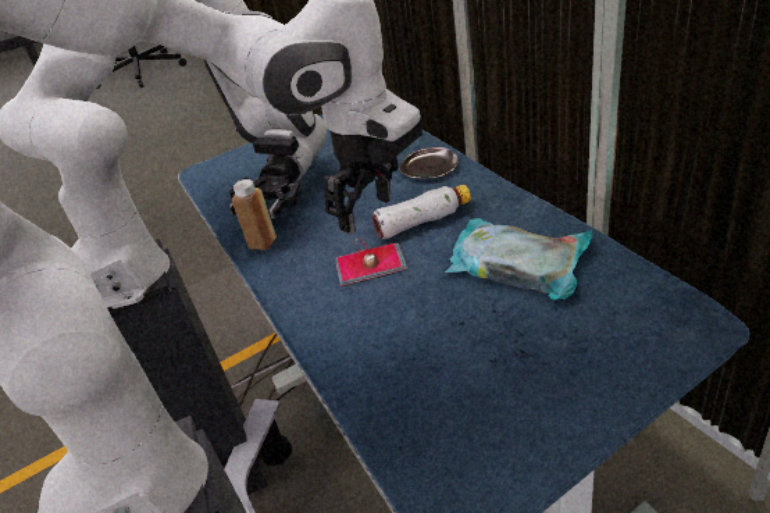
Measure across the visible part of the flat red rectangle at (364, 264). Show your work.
Actual span ≈ 12.9 cm
Edge pixels: (337, 272), (403, 255)
Span in pixels = √((403 - 337)² + (272 - 255)²) = 68 px
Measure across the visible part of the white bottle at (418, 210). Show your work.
Actual span ≈ 19.5 cm
Edge pixels: (375, 226), (462, 195)
Span in pixels = √((462 - 375)² + (226 - 195)²) = 92 px
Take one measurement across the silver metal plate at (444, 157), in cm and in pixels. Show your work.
Actual span ≈ 13.7 cm
Edge pixels: (401, 163), (458, 163)
Span in pixels = 458 - 401 = 57 px
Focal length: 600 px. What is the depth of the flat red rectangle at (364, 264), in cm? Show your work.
Distance from the camera = focal length · actual span / span in pixels = 600 · 12.9 / 68 = 113.8 cm
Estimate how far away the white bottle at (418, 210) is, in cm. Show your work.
Distance from the camera = focal length · actual span / span in pixels = 600 · 19.5 / 92 = 127.2 cm
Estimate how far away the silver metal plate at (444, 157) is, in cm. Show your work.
Distance from the camera = focal length · actual span / span in pixels = 600 · 13.7 / 57 = 144.2 cm
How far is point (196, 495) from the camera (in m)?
0.80
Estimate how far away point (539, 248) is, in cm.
109.5
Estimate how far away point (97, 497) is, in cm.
72.5
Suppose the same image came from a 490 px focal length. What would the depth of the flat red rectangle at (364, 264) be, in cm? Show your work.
Distance from the camera = focal length · actual span / span in pixels = 490 · 12.9 / 68 = 93.0 cm
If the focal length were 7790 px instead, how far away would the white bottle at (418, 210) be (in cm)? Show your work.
Distance from the camera = focal length · actual span / span in pixels = 7790 · 19.5 / 92 = 1651.1 cm
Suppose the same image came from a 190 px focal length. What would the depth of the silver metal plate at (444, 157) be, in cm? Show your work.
Distance from the camera = focal length · actual span / span in pixels = 190 · 13.7 / 57 = 45.7 cm
